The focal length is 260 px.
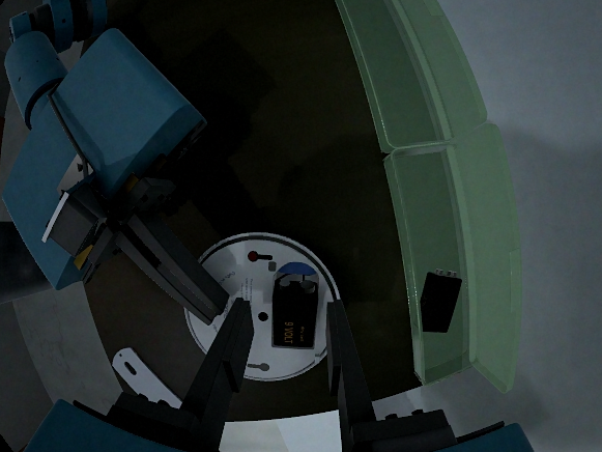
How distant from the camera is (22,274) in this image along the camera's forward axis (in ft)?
0.776

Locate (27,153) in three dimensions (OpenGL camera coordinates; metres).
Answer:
(-0.170, 0.042, -0.091)

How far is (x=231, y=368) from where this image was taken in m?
0.086

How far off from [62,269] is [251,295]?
0.388 ft

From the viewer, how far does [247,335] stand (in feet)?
0.374

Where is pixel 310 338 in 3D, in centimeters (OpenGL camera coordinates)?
(0.5, -6.9, -14.9)

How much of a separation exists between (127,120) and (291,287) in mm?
124

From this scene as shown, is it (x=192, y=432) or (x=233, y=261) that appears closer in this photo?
(x=192, y=432)

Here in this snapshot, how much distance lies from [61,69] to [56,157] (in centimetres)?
7.6

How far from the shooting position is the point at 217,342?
0.304 ft

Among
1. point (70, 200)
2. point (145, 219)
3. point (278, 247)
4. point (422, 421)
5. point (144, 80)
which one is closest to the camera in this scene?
point (422, 421)

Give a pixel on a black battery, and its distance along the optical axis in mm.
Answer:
(287, 317), 142 mm

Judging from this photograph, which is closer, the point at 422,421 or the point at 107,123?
the point at 422,421

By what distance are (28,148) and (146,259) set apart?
0.366ft

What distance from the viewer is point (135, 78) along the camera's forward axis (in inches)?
3.79

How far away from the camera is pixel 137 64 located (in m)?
0.096

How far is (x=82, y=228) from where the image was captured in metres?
0.079

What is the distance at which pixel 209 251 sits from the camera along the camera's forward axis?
0.501 ft

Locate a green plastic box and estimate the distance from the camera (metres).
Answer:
(449,189), 0.181 metres
